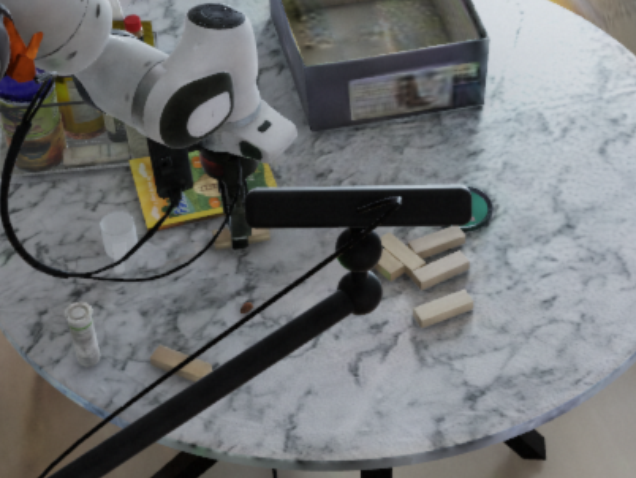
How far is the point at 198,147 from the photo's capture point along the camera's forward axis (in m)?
1.722

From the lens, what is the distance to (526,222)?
74.21 inches

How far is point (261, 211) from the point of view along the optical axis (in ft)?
3.476

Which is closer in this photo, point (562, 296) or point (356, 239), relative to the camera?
point (356, 239)

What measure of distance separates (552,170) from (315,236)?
35.7 cm

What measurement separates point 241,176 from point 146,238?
0.144m

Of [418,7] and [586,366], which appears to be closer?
[586,366]

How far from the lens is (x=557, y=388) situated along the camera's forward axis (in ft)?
5.503

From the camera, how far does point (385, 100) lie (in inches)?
79.48

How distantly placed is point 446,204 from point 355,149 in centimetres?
95.9

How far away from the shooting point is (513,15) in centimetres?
222.5

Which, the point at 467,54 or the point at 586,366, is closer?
the point at 586,366

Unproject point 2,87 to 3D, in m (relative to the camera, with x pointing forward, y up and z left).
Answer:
(1.918, 0.209, 0.436)

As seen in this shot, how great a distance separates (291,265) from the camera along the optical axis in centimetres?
184.3

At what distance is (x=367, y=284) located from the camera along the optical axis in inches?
43.71

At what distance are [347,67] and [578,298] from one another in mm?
471

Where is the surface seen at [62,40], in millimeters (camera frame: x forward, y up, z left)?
(1368, 195, 252)
